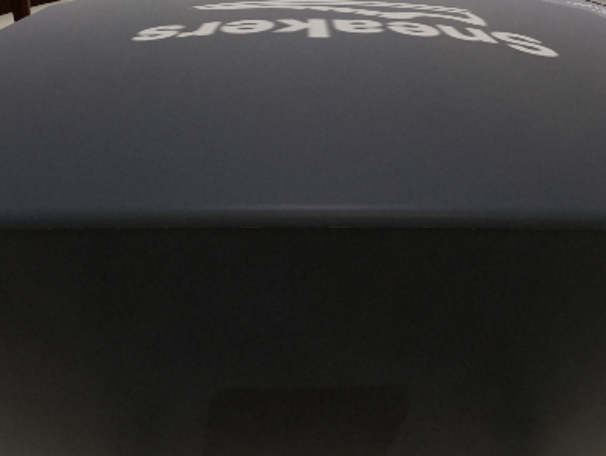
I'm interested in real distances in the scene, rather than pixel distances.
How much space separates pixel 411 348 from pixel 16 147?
0.232 ft

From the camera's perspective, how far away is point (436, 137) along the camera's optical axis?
0.06 m

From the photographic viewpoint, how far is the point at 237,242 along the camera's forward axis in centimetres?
5.1

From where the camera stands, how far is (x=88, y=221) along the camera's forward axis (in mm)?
50

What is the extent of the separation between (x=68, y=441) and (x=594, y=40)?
21.0 centimetres

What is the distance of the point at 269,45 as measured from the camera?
0.343 ft

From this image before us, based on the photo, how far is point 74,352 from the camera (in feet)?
0.21

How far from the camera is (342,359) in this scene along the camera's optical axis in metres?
0.06

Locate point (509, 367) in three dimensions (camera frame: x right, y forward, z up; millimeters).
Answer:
(33, 65, -22)

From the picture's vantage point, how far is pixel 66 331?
0.199ft

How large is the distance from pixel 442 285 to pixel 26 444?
98mm

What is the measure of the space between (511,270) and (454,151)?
0.73 inches

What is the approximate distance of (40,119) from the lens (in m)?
0.07

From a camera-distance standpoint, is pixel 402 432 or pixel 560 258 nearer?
pixel 560 258

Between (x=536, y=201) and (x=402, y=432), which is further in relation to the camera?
(x=402, y=432)

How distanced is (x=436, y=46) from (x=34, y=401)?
122 mm

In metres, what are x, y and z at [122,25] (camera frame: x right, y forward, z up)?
(-0.062, 0.138, 0.070)

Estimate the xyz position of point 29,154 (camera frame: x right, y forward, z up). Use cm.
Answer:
(-4.3, 6.3, 1.2)

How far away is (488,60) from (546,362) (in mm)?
72

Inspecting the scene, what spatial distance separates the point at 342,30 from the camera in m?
0.12
